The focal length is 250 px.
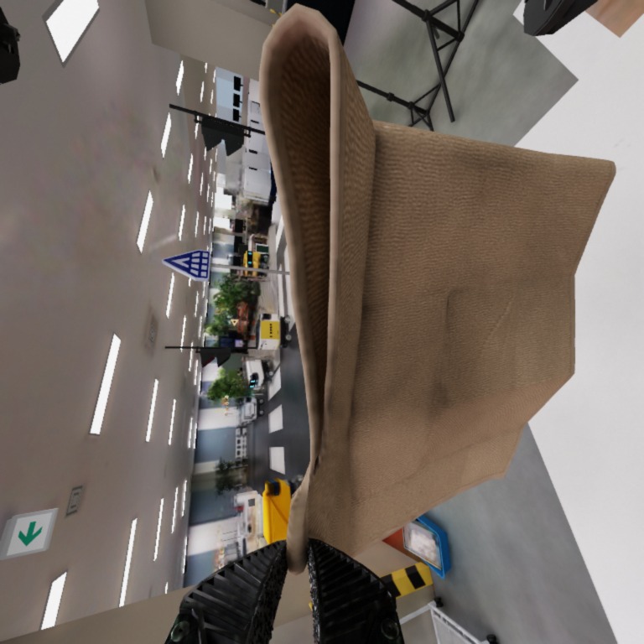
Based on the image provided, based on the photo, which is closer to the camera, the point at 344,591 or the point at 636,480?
the point at 344,591

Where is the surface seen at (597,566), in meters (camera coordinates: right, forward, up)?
(0.384, 0.355, -0.341)

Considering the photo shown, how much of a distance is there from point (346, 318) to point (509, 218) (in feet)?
0.583

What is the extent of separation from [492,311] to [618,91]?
0.427m

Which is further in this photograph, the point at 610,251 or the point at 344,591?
the point at 610,251

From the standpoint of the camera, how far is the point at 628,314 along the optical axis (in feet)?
1.106

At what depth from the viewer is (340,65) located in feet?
0.191

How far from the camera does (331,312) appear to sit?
85 mm

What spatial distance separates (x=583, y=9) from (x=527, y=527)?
1720 millimetres

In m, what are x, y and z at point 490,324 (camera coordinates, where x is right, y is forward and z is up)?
(0.149, 0.226, -0.003)

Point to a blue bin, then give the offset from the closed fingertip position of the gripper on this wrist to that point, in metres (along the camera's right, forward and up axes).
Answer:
(444, 549), offset (0.730, 1.373, -1.234)

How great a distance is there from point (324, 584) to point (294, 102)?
160 mm

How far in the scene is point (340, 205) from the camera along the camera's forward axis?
0.239 feet

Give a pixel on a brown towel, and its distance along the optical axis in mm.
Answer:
(423, 229), 164 mm

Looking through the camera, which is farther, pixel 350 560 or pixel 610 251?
pixel 610 251

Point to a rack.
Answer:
(491, 636)

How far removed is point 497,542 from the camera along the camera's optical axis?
1.260 metres

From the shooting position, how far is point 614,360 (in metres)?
0.348

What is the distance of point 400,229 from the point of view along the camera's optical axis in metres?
0.155

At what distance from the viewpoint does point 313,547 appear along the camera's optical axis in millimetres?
112
